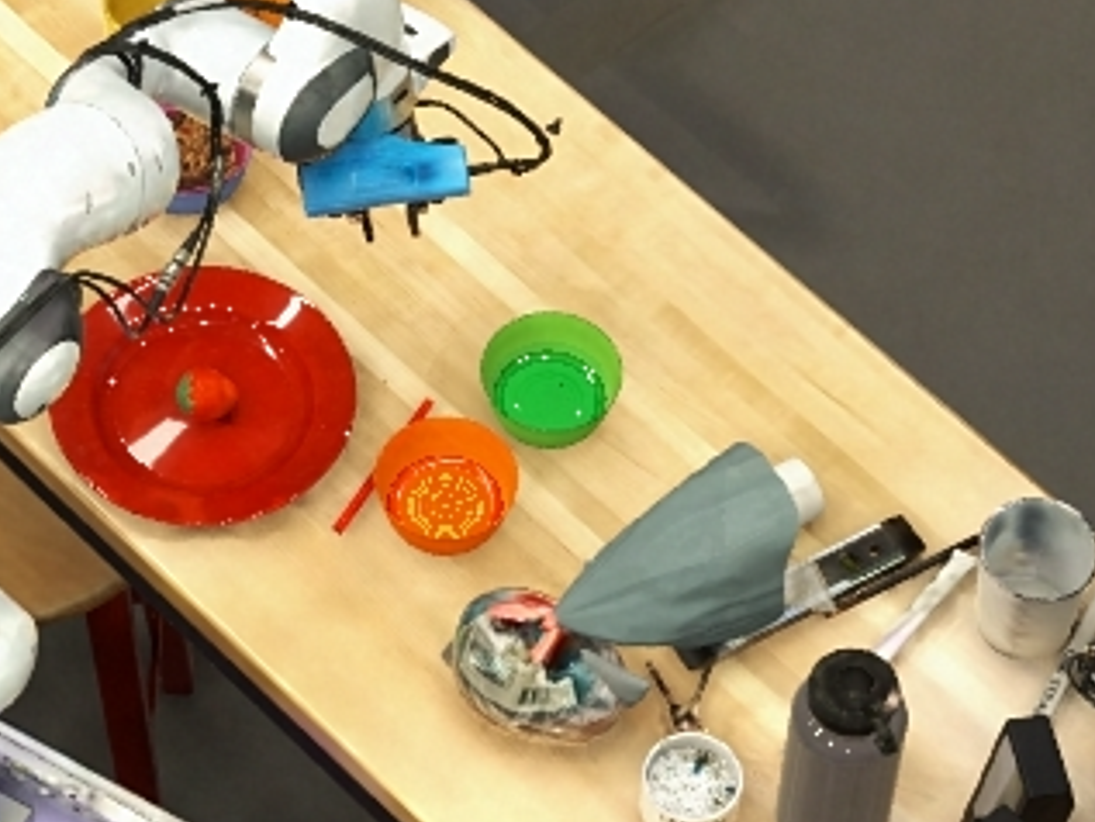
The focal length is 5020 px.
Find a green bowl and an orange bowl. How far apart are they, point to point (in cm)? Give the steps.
Green bowl: pixel (564, 388), depth ≈ 425.4 cm
Orange bowl: pixel (450, 505), depth ≈ 418.5 cm
Offset across the image ≈ 13.6 cm
Depth offset = 425.4 − 418.5 = 6.9 cm
Straight-line distance = √(offset across the image² + depth offset²) = √(13.6² + 6.9²) = 15.3 cm
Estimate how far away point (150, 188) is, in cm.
374.4
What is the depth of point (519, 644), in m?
3.976
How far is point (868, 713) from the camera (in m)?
3.835
